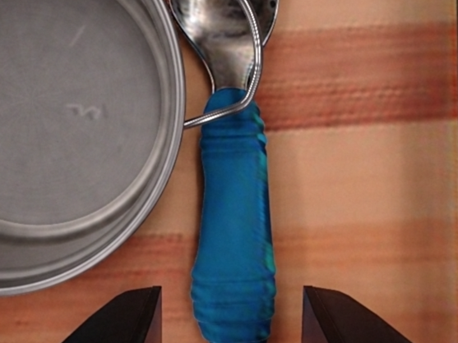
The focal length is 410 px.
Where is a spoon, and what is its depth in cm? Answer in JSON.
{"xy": [244, 288], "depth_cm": 11.8}
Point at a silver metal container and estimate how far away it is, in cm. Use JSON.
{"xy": [6, 55], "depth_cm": 12.3}
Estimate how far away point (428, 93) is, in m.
0.126
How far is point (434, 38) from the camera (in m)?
0.124
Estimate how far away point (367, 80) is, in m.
0.126
